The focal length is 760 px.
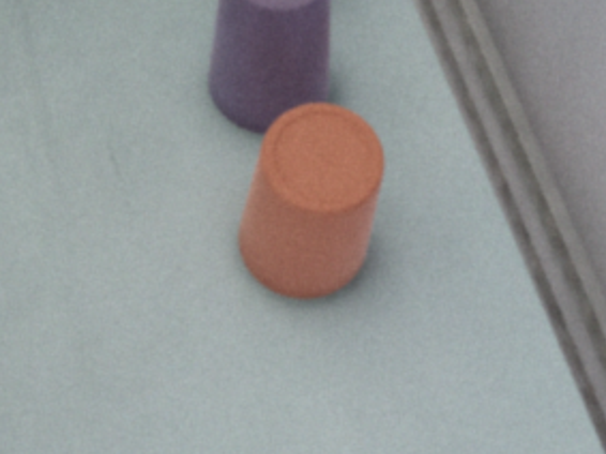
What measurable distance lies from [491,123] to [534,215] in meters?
0.081

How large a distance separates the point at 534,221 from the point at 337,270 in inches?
6.92

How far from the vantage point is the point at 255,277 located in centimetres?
50.7

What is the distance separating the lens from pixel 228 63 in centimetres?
49.3

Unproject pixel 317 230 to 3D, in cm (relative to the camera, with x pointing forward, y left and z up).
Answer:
(40.8, -0.9, -0.1)

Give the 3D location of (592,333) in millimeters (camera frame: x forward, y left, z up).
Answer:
(562, -224, -83)

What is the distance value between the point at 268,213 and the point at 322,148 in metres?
0.047

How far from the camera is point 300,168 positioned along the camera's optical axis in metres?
0.398

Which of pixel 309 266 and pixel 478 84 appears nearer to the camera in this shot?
pixel 309 266

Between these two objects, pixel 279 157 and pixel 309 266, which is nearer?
pixel 279 157

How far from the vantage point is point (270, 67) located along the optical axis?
18.74 inches

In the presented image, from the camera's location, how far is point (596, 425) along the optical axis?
50.5 centimetres

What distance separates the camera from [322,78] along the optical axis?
0.516 meters

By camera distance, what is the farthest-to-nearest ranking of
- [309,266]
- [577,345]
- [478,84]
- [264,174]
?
[478,84]
[577,345]
[309,266]
[264,174]

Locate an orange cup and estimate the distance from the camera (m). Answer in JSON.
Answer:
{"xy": [298, 165], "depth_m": 0.399}

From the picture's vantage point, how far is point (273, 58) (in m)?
0.468

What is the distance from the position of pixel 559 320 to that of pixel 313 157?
251 mm

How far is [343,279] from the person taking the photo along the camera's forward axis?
0.497 m
